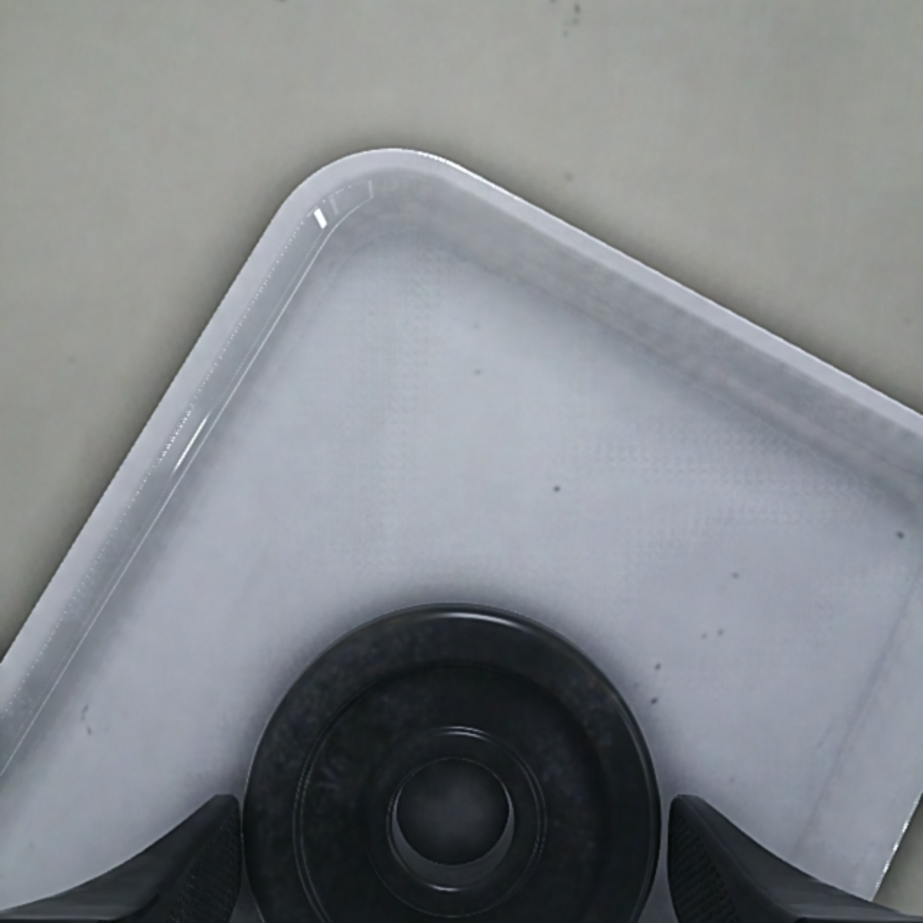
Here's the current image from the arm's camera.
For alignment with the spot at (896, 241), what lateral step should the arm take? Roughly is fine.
right 12cm
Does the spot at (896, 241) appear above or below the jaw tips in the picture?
above
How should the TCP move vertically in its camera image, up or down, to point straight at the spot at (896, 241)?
up
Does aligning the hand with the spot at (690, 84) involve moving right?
yes
